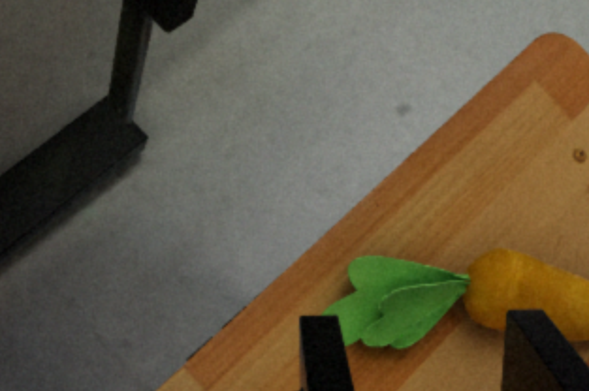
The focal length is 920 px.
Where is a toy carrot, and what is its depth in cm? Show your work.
Location: (493, 290)
Opposite edges: (487, 250), (491, 328)
Span in the image = √((491 − 487)² + (328 − 250)²) = 78 px
Physical span ≈ 3.7 cm
Distance = focal length × physical span ÷ span in the image = 920 × 3.7 ÷ 78 = 43.6 cm
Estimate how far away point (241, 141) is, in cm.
107.6
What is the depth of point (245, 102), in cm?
109.1
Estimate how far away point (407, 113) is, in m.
1.15
